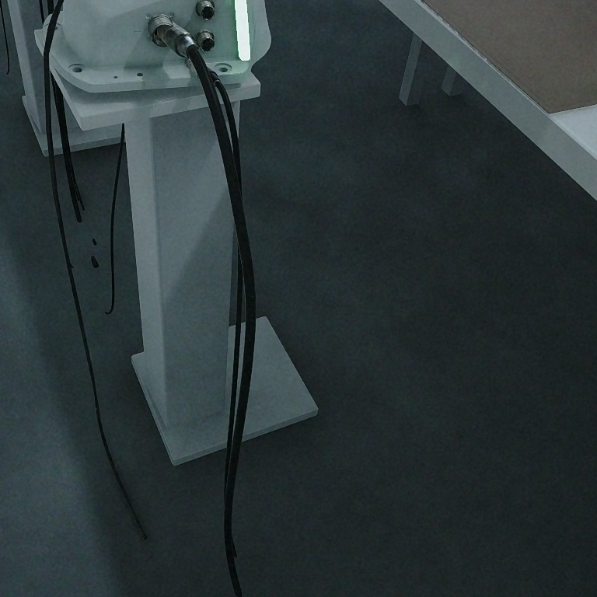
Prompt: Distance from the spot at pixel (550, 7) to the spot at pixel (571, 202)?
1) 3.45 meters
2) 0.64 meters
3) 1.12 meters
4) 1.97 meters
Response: 3

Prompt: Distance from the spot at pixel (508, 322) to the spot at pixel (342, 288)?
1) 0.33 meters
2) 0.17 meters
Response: 1

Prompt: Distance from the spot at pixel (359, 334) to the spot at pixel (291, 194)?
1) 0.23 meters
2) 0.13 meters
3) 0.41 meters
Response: 3

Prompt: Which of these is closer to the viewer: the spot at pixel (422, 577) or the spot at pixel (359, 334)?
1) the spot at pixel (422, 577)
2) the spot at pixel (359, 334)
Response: 1

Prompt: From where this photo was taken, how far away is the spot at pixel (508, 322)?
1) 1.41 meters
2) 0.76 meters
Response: 1

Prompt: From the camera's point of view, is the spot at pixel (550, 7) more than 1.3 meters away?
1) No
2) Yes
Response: 1

